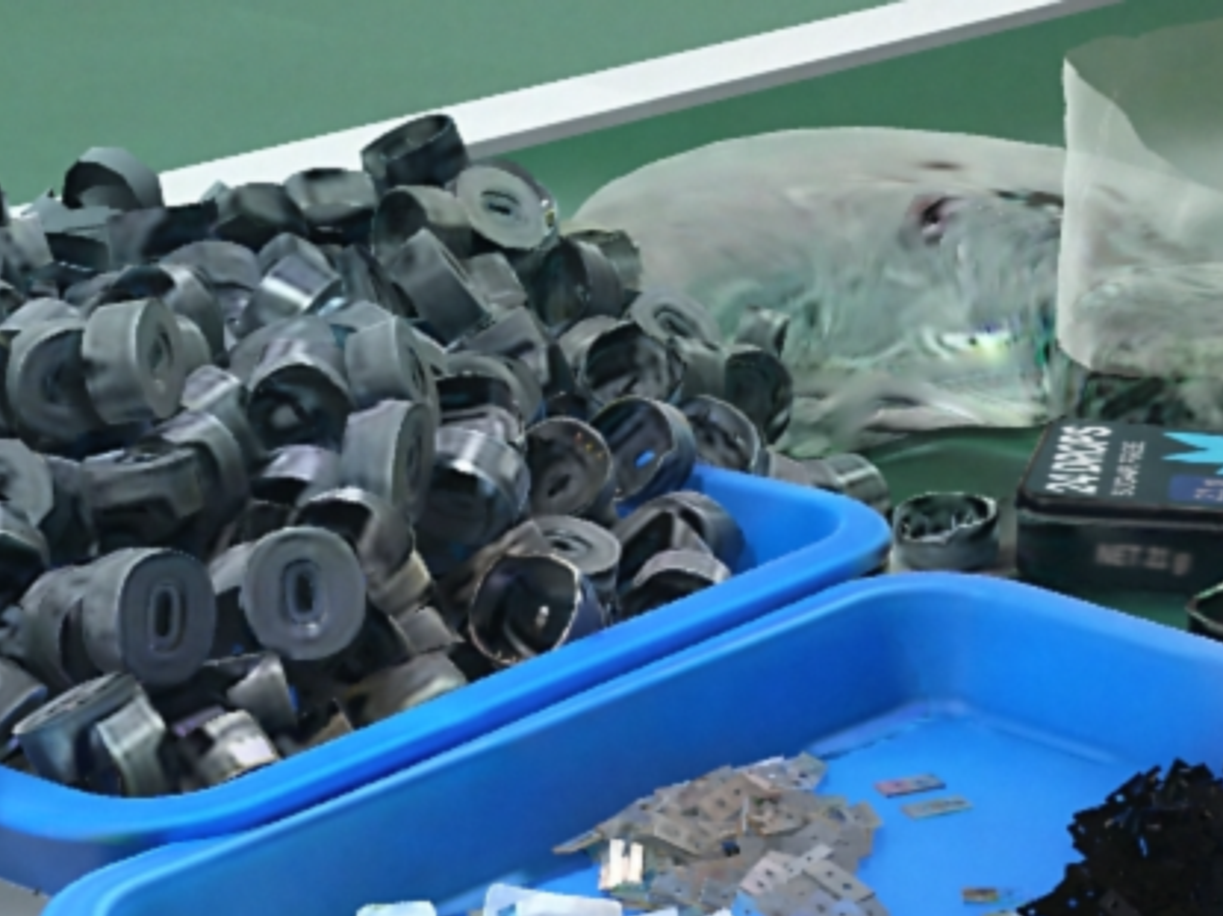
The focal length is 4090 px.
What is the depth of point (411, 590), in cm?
90.8
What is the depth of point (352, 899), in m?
0.825
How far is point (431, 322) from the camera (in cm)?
104.6
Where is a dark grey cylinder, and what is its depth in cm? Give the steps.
Location: (131, 622)
Edges: (148, 547), (148, 682)
Size in pixels = 682 - 547 = 135 px
Real size ≈ 2.8 cm
Depth = focal length × real size / size in pixels = 4090 × 2.8 / 135 = 84.8 cm
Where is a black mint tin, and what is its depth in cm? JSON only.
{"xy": [1153, 552], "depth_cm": 101.8}
